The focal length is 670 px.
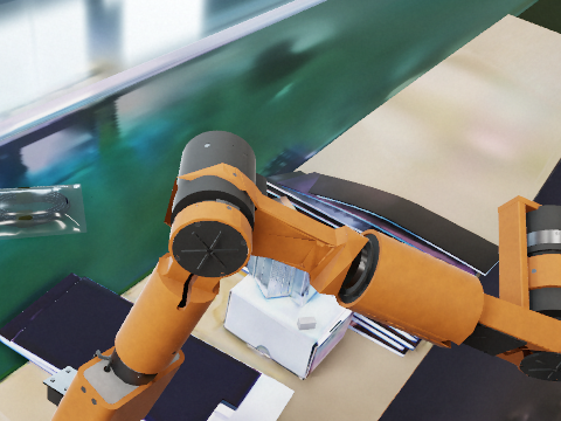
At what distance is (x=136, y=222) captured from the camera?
101.8 cm

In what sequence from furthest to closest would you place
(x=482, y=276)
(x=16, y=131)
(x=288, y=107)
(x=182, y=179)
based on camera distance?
(x=482, y=276) > (x=288, y=107) > (x=16, y=131) > (x=182, y=179)

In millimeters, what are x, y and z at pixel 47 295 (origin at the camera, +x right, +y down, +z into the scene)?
(-301, 109, 868)

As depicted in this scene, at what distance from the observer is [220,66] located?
142.9 centimetres

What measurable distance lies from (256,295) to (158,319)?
1.345 ft

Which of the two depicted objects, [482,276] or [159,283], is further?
[482,276]

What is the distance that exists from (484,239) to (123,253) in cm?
56.5

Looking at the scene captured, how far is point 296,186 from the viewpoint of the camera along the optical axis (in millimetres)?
1060

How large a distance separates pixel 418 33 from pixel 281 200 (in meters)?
1.05

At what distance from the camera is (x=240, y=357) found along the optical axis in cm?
84.0

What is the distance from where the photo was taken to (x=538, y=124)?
1.41m

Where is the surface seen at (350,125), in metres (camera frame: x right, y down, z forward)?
(0.136, -0.166, 1.319)

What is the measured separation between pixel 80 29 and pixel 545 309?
1.22m

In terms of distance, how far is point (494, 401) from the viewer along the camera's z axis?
69.70 inches

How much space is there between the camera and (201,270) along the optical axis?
0.42 metres

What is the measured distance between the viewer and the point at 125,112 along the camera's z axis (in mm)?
1242

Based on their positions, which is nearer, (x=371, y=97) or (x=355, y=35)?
(x=371, y=97)
